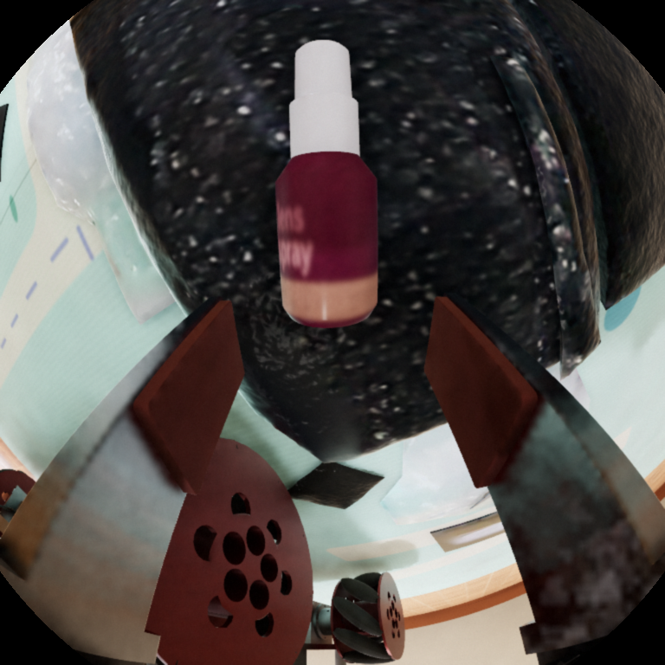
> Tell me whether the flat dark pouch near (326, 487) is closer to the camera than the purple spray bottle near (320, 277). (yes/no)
No
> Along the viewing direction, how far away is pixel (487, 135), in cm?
About 7.7 cm
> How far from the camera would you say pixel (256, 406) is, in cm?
About 14.3 cm
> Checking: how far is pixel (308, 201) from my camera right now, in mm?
About 65 mm
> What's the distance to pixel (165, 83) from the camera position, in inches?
About 2.5 in
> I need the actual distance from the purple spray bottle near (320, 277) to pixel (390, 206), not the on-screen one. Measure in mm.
About 43 mm
